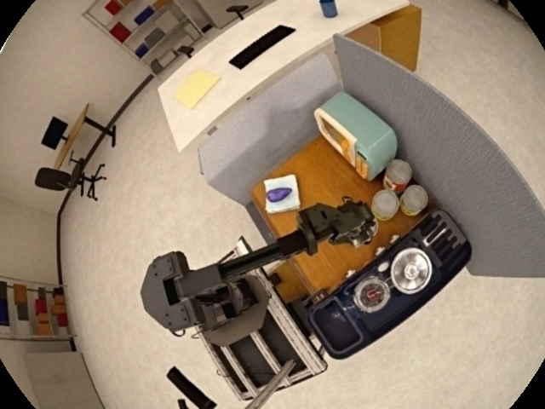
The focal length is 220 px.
Need depth of the silver pot lid at (410, 271) from the camera.
around 387 millimeters

Let me know the depth of the spot at pixel (279, 218).
around 636 millimeters

From this vantage point, how far off is the teal toy microwave at (365, 136)?
around 440 millimeters

Estimate the distance between the camera and the spot at pixel (335, 116).
around 484 millimeters

